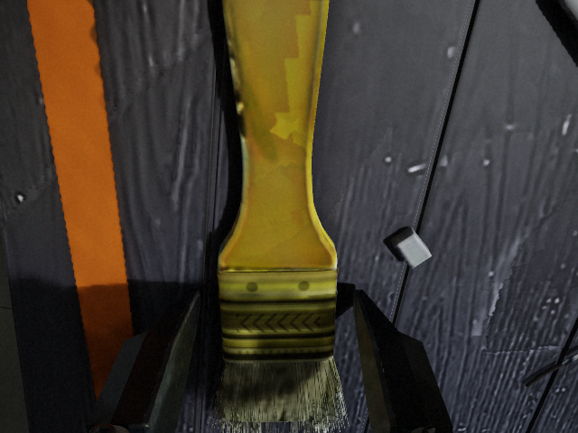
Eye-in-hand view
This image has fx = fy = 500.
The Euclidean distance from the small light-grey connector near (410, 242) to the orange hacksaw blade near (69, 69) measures one hundred two millimetres.
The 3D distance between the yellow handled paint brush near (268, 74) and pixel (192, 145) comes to thirty-one millimetres.
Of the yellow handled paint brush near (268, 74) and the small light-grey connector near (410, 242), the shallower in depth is the yellow handled paint brush.
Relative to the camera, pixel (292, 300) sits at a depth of one hundred forty-eight millimetres.
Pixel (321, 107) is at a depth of one hundred thirty-four millimetres.
